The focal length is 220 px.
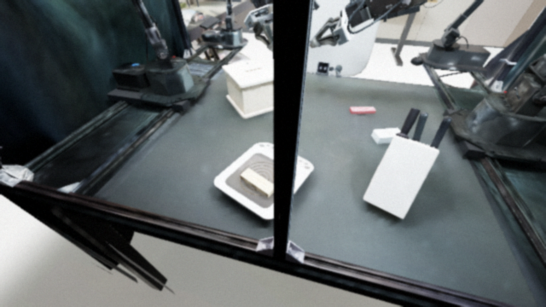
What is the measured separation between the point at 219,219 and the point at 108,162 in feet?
1.009

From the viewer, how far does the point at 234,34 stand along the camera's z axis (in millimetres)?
1029

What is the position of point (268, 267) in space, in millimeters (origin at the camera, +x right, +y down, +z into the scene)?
(-8, 195, 371)

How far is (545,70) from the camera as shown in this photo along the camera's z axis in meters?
0.440

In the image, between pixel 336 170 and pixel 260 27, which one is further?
pixel 260 27

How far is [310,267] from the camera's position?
35.2 cm

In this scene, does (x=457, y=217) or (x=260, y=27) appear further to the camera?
(x=260, y=27)

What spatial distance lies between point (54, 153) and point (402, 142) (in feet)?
2.552

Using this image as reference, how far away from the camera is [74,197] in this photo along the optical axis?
438 millimetres

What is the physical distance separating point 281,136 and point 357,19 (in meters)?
0.490

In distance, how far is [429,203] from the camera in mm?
443

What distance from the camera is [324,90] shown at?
78.5 cm

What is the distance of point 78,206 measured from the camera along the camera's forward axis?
1.421 ft

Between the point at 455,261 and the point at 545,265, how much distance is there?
140 mm

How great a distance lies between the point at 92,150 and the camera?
0.559m

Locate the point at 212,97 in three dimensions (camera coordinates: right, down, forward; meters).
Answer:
(-0.211, -0.193, 0.750)

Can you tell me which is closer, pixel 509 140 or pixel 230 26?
pixel 509 140
